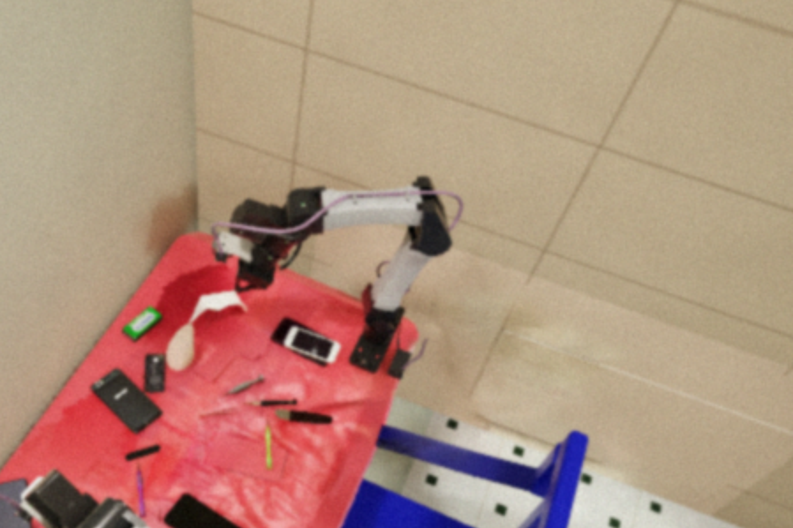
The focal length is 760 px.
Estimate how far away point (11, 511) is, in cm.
144.8
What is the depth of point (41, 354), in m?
1.51
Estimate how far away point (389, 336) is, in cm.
170.9
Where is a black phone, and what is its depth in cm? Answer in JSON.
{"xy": [203, 527], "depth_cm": 147.8}
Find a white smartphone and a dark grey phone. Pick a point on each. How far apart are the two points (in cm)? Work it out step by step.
White smartphone: at (313, 345), depth ≈ 174.2 cm
Dark grey phone: at (122, 385), depth ≈ 163.7 cm
Offset in the image plane ≈ 41.7 cm
Depth offset = 174.2 - 163.7 = 10.5 cm
Straight-line distance = sqrt(offset in the image plane^2 + depth offset^2) = sqrt(41.7^2 + 10.5^2) = 43.0 cm
